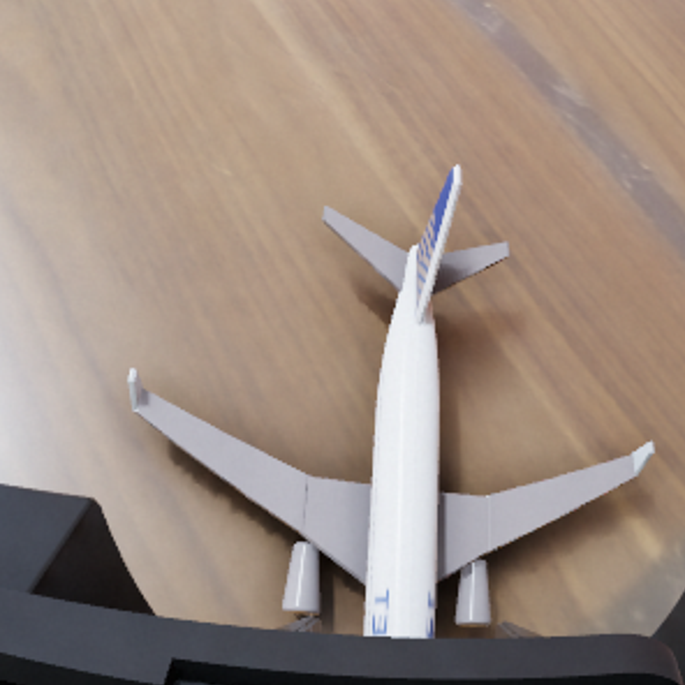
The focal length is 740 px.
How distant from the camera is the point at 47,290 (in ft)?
0.619

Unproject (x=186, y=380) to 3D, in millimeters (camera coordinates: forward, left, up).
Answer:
(186, 40, -10)

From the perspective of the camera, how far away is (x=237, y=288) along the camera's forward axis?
0.658ft

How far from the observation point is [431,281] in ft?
0.569

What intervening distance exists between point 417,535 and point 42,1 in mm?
224

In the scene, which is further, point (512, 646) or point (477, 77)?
point (477, 77)

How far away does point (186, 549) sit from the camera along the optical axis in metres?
0.167

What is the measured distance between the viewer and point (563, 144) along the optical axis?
0.828 feet

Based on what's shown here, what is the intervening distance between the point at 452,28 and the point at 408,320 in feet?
0.500

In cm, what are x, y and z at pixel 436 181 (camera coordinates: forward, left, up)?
(23.2, -3.0, 5.2)

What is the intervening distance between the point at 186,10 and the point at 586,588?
23.2 centimetres

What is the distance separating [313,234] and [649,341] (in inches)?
4.32

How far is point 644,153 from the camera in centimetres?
26.0

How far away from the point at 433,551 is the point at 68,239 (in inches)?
5.03

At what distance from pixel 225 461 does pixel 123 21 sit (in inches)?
6.57

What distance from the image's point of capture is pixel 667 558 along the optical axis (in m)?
0.186

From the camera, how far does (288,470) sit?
166 mm

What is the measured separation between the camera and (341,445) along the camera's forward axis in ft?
0.610

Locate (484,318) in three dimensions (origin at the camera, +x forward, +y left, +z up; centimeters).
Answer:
(21.1, -4.1, 0.7)
